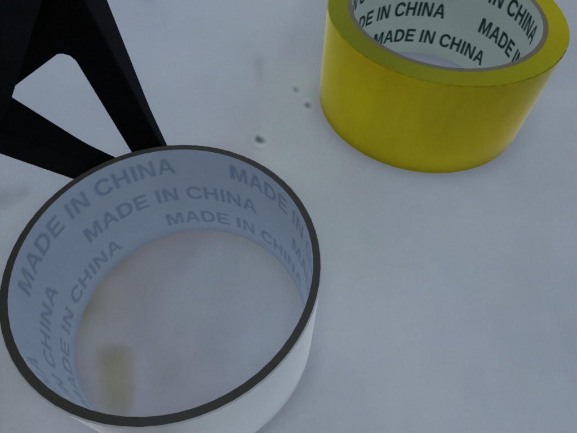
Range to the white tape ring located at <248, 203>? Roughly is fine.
about 6 inches
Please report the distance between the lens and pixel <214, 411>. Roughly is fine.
about 4 inches
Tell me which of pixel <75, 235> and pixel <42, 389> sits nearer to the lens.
pixel <42, 389>
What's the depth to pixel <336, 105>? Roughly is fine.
about 8 inches
